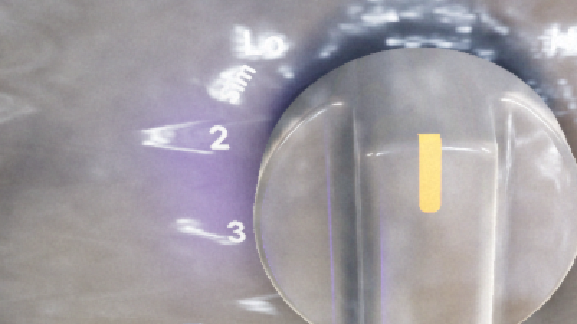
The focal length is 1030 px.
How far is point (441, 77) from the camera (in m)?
0.144
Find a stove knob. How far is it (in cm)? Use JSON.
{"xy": [397, 226], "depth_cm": 13.2}
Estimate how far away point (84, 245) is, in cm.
17.8
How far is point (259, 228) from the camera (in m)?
0.155
